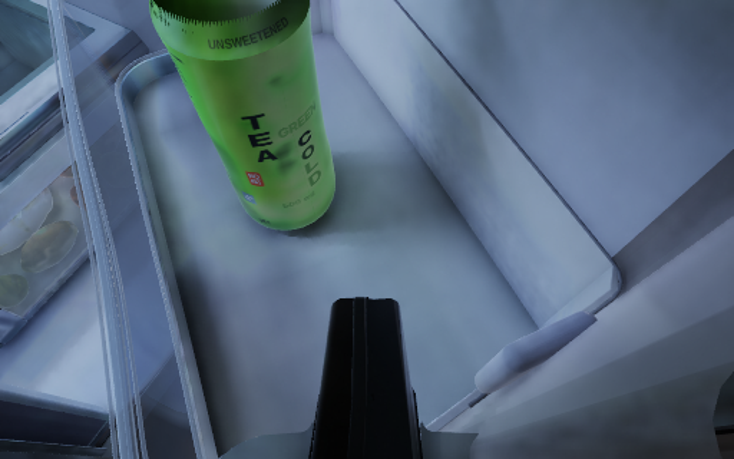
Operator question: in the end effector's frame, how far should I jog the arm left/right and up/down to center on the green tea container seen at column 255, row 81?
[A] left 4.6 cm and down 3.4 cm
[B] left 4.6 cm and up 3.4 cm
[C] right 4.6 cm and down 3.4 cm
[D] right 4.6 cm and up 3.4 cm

[B] left 4.6 cm and up 3.4 cm

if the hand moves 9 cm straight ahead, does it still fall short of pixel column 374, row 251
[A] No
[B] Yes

[B] Yes

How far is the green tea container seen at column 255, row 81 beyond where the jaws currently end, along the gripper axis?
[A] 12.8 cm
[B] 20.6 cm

[A] 12.8 cm

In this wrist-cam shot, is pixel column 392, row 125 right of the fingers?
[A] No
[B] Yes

[B] Yes

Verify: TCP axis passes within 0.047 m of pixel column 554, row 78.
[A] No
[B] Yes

[A] No

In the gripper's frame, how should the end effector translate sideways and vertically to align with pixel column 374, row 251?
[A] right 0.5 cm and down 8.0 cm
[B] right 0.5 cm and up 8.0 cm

[A] right 0.5 cm and down 8.0 cm

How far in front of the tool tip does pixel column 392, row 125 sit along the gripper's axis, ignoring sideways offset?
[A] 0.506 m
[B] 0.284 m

[B] 0.284 m

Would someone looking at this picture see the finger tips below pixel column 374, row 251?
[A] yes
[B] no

[A] yes

